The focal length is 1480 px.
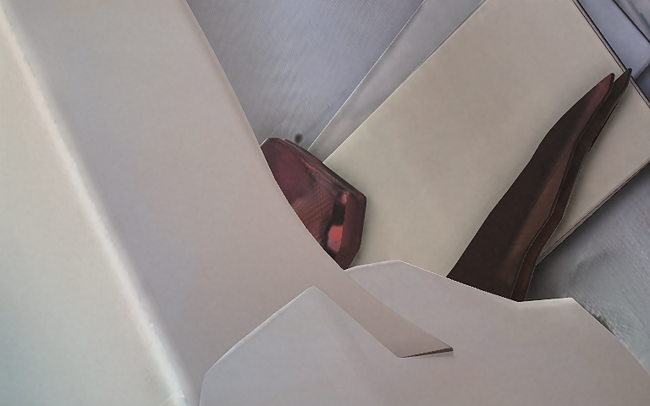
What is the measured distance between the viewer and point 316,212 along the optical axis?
578 mm

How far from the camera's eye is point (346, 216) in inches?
22.48

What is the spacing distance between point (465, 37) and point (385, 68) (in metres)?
0.04

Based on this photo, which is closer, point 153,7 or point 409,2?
point 153,7

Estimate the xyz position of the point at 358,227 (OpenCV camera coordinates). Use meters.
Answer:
(0.013, 0.009, 0.577)

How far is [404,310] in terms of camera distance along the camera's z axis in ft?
1.39

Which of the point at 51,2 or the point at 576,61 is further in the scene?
the point at 576,61

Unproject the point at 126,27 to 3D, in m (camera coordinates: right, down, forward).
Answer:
(-0.055, -0.049, 0.408)

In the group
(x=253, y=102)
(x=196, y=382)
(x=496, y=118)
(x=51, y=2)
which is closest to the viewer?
(x=196, y=382)

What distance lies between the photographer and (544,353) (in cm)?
45.8

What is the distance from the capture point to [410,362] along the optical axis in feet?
1.33

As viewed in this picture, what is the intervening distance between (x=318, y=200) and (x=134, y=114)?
19.4 cm

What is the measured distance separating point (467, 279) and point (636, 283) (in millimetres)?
63

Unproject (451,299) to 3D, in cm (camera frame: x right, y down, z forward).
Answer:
(3.8, 2.9, 44.5)

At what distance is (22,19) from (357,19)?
22.2cm

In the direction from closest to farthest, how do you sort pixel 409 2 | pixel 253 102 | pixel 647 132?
pixel 647 132 → pixel 409 2 → pixel 253 102

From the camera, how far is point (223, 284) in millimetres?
374

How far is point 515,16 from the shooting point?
0.53m

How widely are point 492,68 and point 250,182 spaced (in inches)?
6.39

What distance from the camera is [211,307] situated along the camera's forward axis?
367mm

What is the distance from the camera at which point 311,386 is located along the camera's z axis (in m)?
0.37

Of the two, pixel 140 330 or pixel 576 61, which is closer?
pixel 140 330

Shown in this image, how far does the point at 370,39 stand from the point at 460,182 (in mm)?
76
